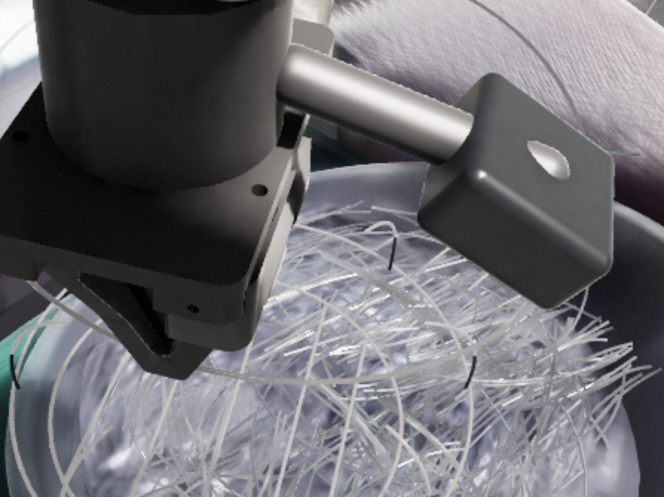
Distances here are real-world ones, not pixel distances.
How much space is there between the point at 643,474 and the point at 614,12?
27.8 cm

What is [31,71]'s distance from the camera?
29.66 inches

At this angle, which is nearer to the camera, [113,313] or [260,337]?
[113,313]

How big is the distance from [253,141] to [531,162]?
62 millimetres

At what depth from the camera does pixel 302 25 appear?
0.273m

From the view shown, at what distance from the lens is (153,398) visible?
22.94 inches

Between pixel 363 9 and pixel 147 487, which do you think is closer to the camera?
pixel 147 487

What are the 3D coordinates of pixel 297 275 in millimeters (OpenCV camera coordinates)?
(-23, 18, 656)

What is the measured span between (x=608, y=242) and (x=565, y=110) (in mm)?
489

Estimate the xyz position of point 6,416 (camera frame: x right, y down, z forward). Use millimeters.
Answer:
(-201, 104, 601)

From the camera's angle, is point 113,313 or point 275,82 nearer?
point 275,82

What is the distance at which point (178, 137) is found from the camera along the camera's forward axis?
0.210 metres

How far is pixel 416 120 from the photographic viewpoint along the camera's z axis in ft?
0.725

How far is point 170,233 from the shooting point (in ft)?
0.694

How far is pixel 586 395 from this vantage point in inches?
22.08

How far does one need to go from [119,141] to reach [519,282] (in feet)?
0.311

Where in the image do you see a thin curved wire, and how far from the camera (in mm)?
(12, 350), 492 mm

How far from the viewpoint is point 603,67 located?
63.7 cm
